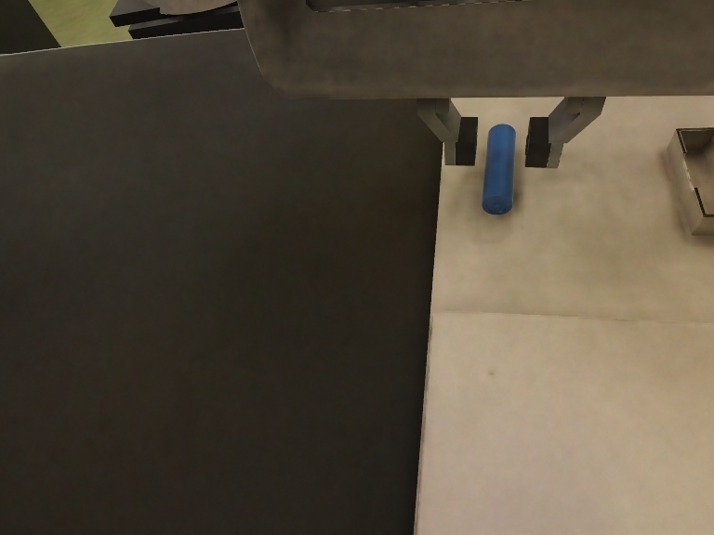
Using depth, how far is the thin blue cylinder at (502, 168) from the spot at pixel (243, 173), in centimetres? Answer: Roughly 15.4 centimeters
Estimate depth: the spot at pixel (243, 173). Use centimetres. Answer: Roughly 28.7 centimeters
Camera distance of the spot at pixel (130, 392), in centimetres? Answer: Roughly 21.7 centimeters
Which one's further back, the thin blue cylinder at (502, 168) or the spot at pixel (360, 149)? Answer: The spot at pixel (360, 149)
